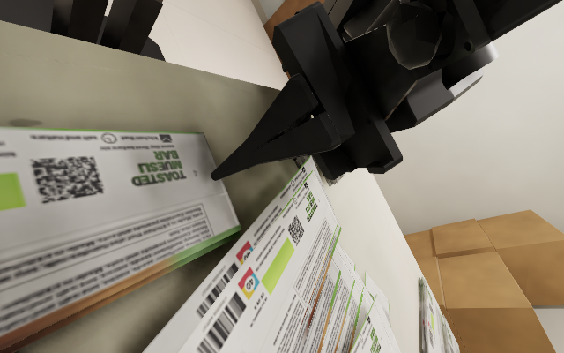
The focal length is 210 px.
Question: Between the white flat packet at (434, 318) and the surface at (453, 272), what's the distance? Report lengths in cm. Write numbers in words.
Answer: One hundred twenty-two centimetres.

Question: Say the depth of the white flat packet at (434, 318). Report lengths in cm. Write numbers in words.
Answer: Forty-four centimetres.

Question: Which is nearest the camera out of the surface at (291, 254) and the surface at (105, 209)?
Answer: The surface at (105, 209).

Question: distance from camera to the surface at (387, 103)? Report lengths in cm. Write numbers in words.
Answer: Eleven centimetres.

